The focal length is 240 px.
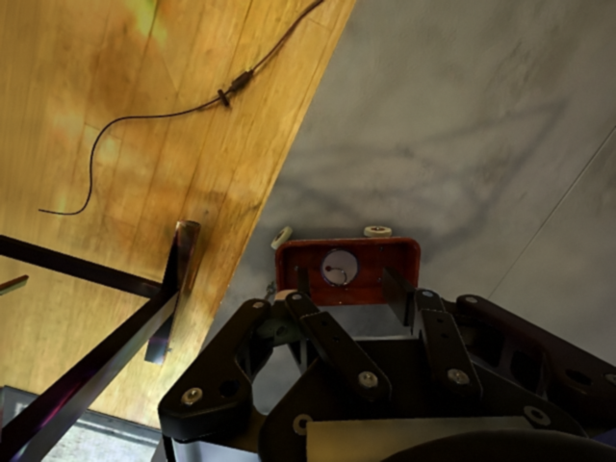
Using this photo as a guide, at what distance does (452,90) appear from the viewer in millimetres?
179

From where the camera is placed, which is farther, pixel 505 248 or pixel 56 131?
pixel 56 131

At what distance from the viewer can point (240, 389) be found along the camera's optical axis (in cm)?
6.8

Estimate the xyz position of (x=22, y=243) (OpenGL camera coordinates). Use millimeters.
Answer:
(-1012, -46, -850)

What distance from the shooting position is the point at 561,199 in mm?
201

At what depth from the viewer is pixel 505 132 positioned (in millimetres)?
187

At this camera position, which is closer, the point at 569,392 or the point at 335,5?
the point at 569,392

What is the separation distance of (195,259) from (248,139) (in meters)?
0.54

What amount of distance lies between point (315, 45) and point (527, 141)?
860 millimetres

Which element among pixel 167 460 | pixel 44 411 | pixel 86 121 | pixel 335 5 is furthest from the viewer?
pixel 86 121

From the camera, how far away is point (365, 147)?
0.19 metres

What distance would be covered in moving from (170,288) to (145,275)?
222mm

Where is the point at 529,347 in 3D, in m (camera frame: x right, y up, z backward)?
(0.082, -0.043, -0.089)

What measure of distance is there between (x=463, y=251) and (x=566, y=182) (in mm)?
97

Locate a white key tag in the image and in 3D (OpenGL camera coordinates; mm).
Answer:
(350, 267), at (33, -27, -182)

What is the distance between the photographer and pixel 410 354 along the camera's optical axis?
8.4 cm

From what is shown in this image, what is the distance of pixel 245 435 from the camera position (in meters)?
0.06

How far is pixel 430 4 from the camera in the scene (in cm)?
16.5
